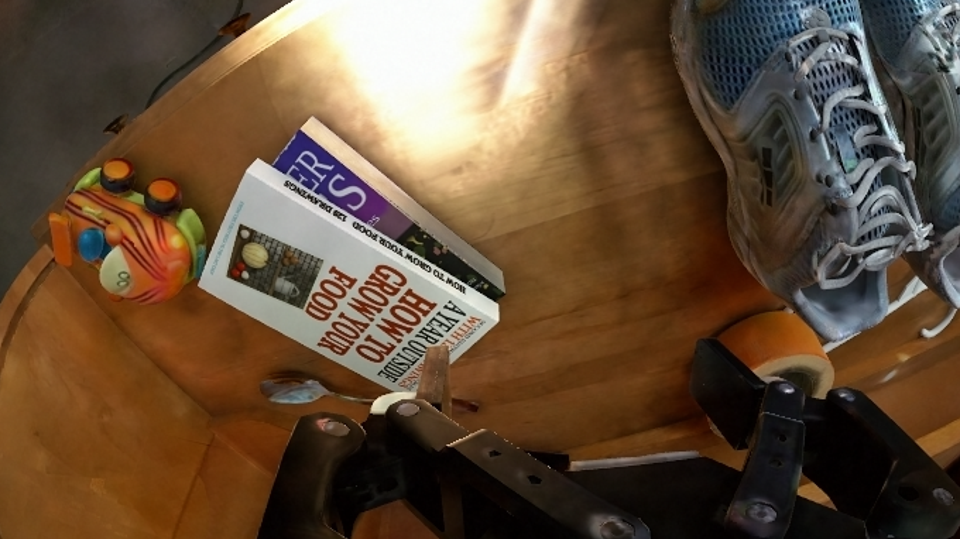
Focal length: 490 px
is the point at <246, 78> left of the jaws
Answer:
yes
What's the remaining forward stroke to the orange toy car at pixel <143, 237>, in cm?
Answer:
11.3cm
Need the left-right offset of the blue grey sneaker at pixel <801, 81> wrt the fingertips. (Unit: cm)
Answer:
right 10.8cm
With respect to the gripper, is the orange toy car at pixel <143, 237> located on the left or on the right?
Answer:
left
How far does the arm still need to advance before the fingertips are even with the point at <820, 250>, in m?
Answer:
0.028m
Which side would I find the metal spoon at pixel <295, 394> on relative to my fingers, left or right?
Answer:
left
